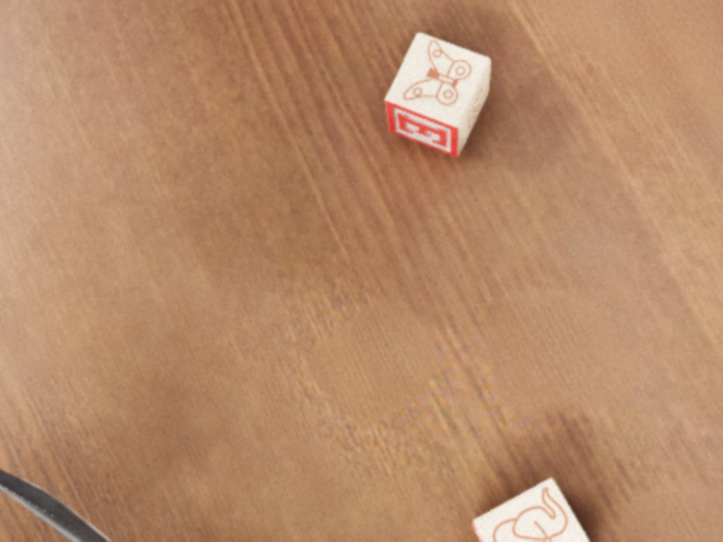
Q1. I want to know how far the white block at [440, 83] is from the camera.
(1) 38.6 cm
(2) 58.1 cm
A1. 1

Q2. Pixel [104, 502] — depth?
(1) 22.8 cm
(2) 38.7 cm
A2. 2

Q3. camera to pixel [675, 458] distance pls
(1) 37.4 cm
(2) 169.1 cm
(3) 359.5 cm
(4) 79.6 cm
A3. 1

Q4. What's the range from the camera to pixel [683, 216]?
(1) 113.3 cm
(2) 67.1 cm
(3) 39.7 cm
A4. 3

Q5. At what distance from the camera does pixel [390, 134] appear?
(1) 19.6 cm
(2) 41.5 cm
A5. 2

